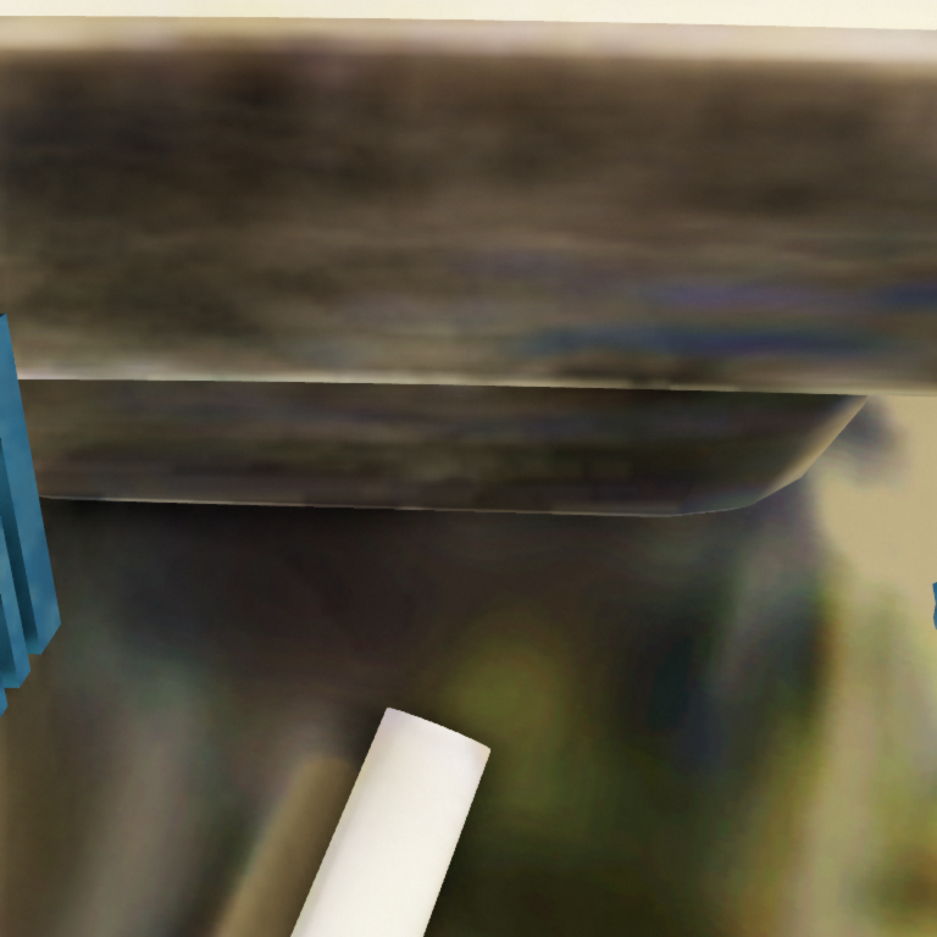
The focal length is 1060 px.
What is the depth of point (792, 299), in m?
0.077
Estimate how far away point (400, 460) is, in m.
0.124
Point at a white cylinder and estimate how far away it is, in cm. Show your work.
Position in the image: (402, 849)
Edge pixels: (339, 820), (448, 865)
Size in the image = sqrt((448 - 339)^2 + (865 - 820)^2) = 118 px
Physical size ≈ 1.5 cm
Distance from the camera = focal length * physical size / size in the image = 1060 * 1.5 / 118 = 13.5 cm
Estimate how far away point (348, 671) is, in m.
0.148
